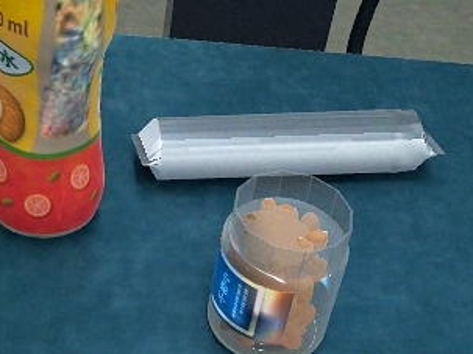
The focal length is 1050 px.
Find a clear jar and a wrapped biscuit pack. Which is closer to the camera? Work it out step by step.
Clear jar: pixel (309, 230), depth ≈ 54.0 cm
Wrapped biscuit pack: pixel (320, 147), depth ≈ 65.3 cm
Compare the depths: 54.0 < 65.3
Closer to the camera: clear jar
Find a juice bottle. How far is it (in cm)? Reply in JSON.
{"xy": [64, 56], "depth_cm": 51.0}
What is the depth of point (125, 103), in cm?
70.3
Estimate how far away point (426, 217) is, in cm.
66.8
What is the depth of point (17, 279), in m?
0.57
